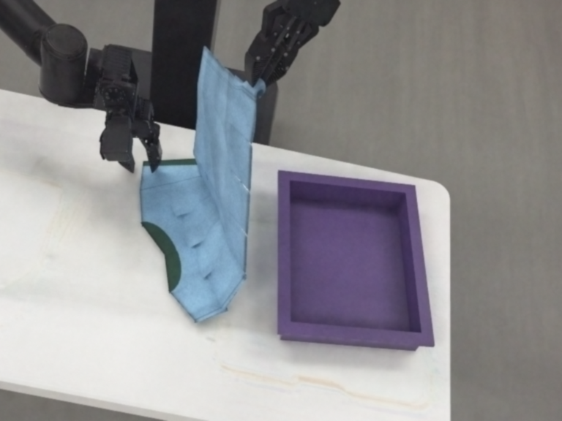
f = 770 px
So how much further back is the surface at (x=120, y=13) than the blue garment seen at (x=205, y=232), then?
1.40 m

The tub seen at (x=353, y=282) is how far from the camera?
1.44 m

Checking: how far is the surface at (x=157, y=370) from the tub seen at (x=353, y=282)?
0.40 m

please estimate depth for the surface at (x=157, y=370)
1.28 m

Give the depth of the surface at (x=39, y=176) relative to the camera.
1.45 m

How far apart are the surface at (x=271, y=336) and the blue garment seen at (x=205, y=232) in real space, point to point?
0.23 m

Is it the case that the surface at (x=271, y=336) is closer to the camera than the surface at (x=509, y=310)?
Yep

